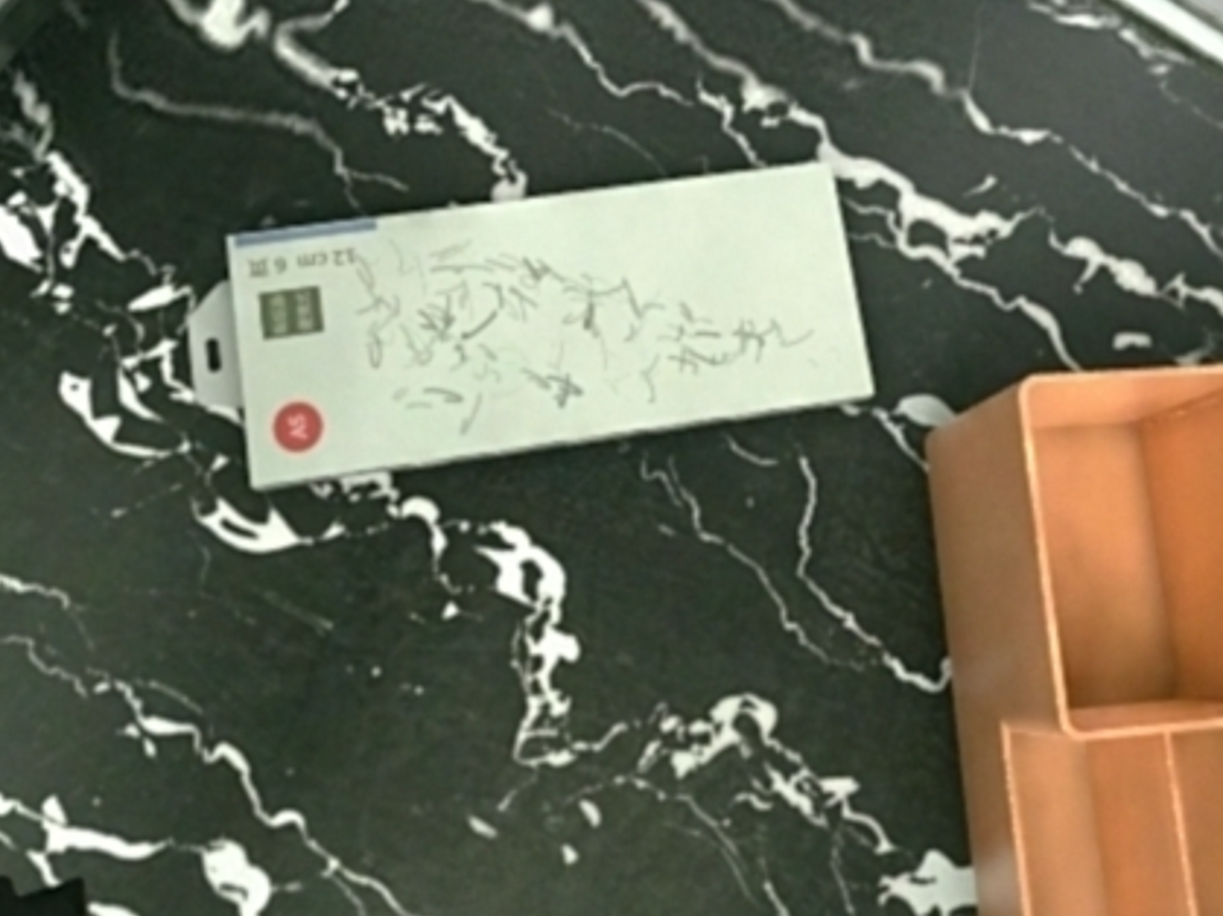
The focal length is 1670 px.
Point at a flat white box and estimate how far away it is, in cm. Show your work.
Location: (439, 334)
Endpoints: (505, 201), (542, 449)
Size in the image = sqrt((542 - 505)^2 + (449 - 201)^2) = 251 px
True size: about 7.1 cm
Distance = focal length * true size / size in the image = 1670 * 7.1 / 251 = 47.2 cm
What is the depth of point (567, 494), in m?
0.468
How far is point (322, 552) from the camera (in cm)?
45.6
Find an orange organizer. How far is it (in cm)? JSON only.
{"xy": [1098, 856], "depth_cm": 45.8}
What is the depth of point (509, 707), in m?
0.452
